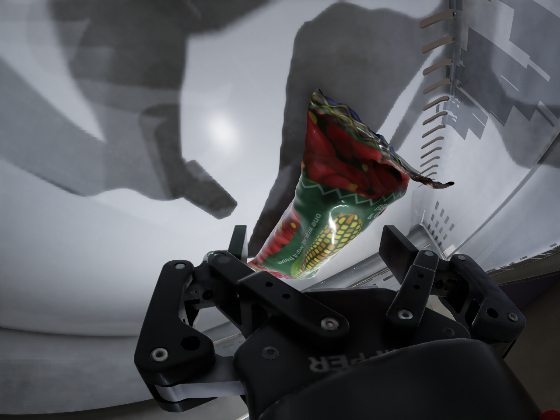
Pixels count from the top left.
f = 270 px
Q: In this image, which is closer: the spot at pixel (136, 213) or the spot at pixel (372, 284)?
A: the spot at pixel (136, 213)
Q: In this image, which is closer: the spot at pixel (100, 334) or the red green food packet at (327, 197)?
A: the red green food packet at (327, 197)
Q: In this image, which is closer: the spot at pixel (69, 277) or the spot at pixel (299, 344)?
A: the spot at pixel (299, 344)
Q: What's the distance to the spot at pixel (199, 400) from the camera position?
A: 2.7 in
Q: What is the distance between the spot at pixel (100, 334) and the spot at pixel (372, 284), measured point to point?
A: 18.1 in
Q: Depth reading at the spot at pixel (158, 358)?
A: 2.4 in
